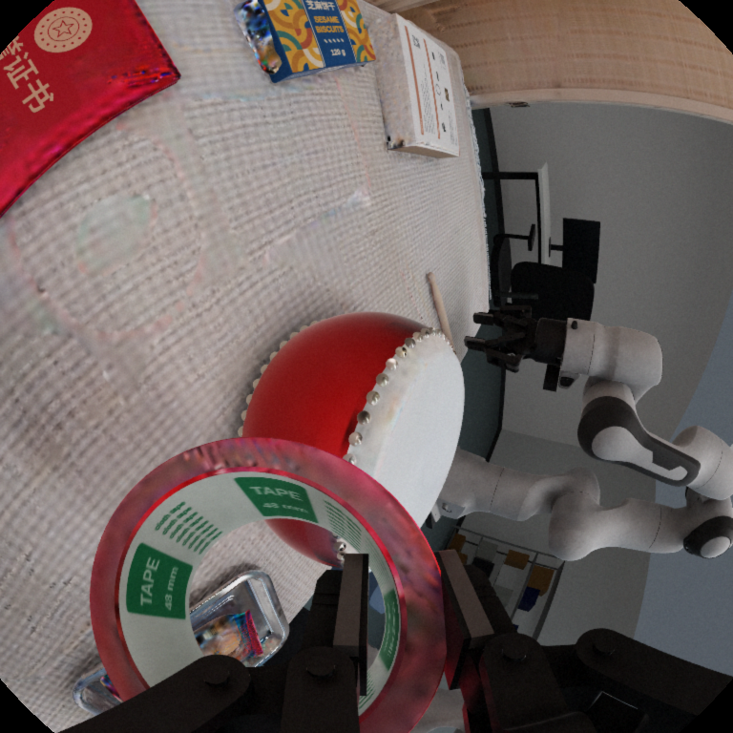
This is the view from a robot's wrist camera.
Along the viewing direction, how far away is the red tape roll located at <141, 534>? In camera coordinates, the red tape roll located at <141, 534> has a depth of 7.5 cm.
What's the depth of the wooden drumstick located at <437, 301> in this frame? In camera coordinates, the wooden drumstick located at <437, 301> has a depth of 54.1 cm.
Pixel <588, 438> vs pixel <408, 520>, which is nearer the lens? Looking at pixel <588, 438> and pixel <408, 520>, the camera sits closer to pixel <408, 520>.
